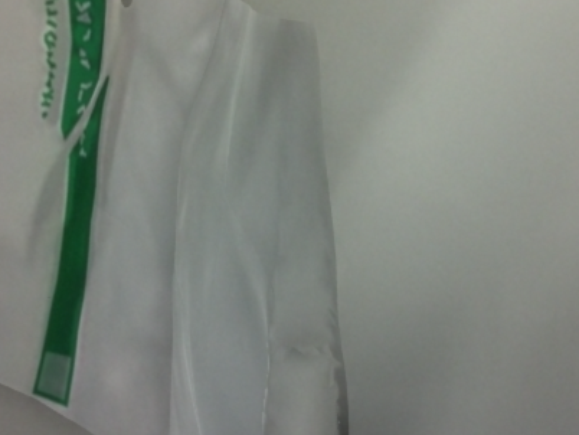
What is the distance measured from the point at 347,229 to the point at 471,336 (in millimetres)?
54

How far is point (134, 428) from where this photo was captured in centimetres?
19.4

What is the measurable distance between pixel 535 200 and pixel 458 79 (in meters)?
0.046

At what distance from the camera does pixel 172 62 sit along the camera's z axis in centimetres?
16.4

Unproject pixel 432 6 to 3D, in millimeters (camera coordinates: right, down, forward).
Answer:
(43, -64, 216)

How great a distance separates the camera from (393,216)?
0.743ft

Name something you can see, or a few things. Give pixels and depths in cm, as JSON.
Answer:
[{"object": "white plastic bag", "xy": [153, 97], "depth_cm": 16.9}]

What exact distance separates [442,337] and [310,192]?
0.164m

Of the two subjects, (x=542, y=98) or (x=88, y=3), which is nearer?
(x=88, y=3)

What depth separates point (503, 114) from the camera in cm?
22.2

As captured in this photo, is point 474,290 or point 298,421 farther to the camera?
point 474,290

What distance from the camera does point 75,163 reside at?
196 mm

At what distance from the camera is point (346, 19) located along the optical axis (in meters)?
0.217

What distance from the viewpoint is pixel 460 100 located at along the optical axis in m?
0.221

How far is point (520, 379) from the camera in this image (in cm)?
23.6

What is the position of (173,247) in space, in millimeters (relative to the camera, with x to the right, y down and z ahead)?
(-27, 7, 169)

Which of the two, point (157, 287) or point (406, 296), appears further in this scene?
point (406, 296)

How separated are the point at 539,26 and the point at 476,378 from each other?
0.373 feet
